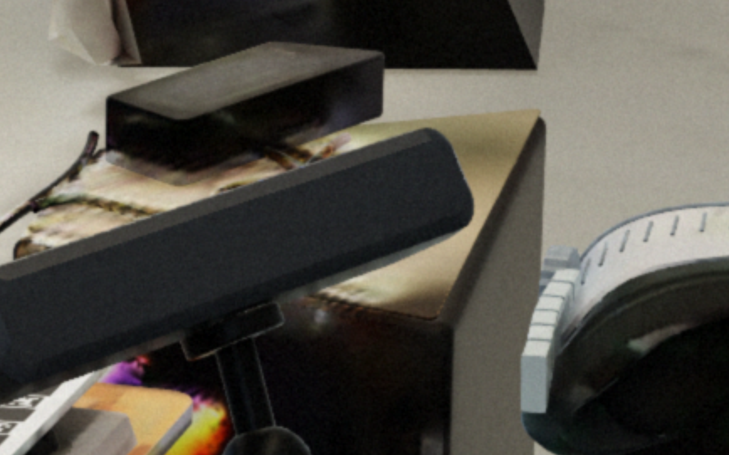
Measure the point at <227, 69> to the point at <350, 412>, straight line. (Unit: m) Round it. Roughly 0.4 m.
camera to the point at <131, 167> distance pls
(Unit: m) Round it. 2.9 m or so.
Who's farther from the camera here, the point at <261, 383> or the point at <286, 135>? The more distant is the point at <286, 135>.
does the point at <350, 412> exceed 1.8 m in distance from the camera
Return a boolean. true
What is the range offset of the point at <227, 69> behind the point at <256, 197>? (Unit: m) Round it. My estimate is 2.0 m.
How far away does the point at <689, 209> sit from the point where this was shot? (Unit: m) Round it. 1.6 m.
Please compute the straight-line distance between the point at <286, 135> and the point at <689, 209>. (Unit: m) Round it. Roughly 1.4 m in a straight line.
